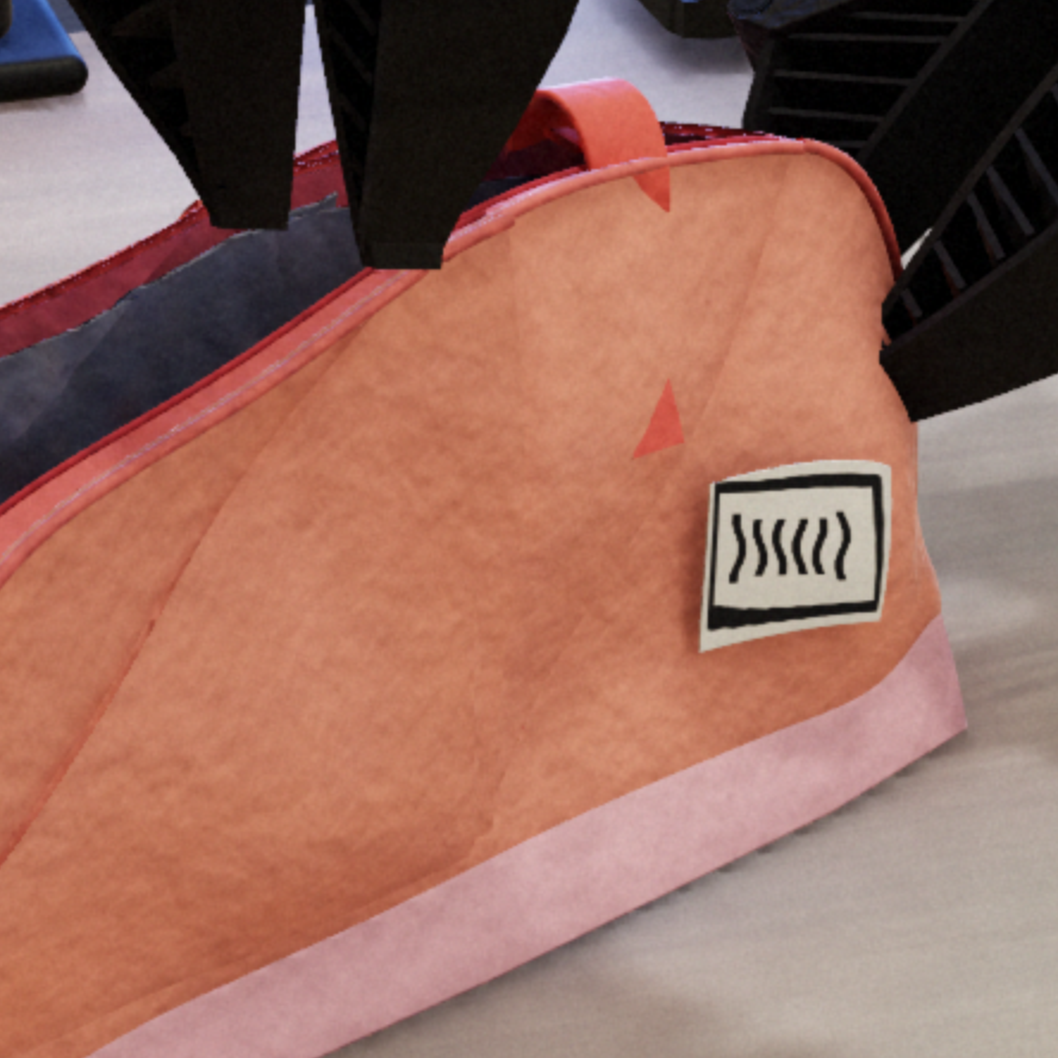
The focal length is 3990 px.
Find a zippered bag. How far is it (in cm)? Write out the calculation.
Location: (534, 556)
Edge pixels: (107, 255), (453, 997)
Span in the image = sqrt((453 - 107)**2 + (997 - 255)**2) = 819 px
Real span ~ 12.0 cm
Distance = focal length * real span / span in the image = 3990 * 12.0 / 819 = 58.5 cm
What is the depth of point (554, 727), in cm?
59.8
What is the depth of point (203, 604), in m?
0.548
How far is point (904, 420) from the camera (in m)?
0.629
